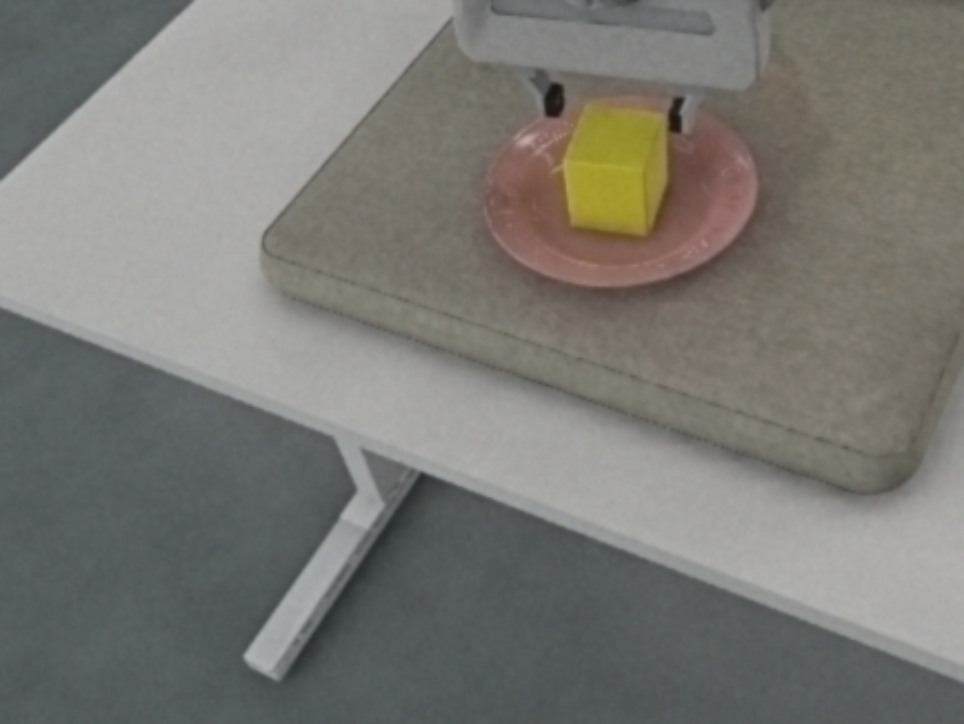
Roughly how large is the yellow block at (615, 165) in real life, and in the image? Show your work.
Real size ≈ 8.5 cm
Endpoints: (608, 230), (622, 108)
Size in pixels = √((622 − 608)² + (230 − 108)²) = 123 px
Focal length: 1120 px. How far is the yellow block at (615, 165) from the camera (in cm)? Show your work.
Distance = focal length × real size ÷ size in pixels = 1120 × 8.5 ÷ 123 = 77.4 cm
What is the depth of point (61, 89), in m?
2.276
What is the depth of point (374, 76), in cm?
103.4
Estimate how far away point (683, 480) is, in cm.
75.7
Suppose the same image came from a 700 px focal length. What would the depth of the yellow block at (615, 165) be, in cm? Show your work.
Distance = focal length × real size ÷ size in pixels = 700 × 8.5 ÷ 123 = 48.4 cm
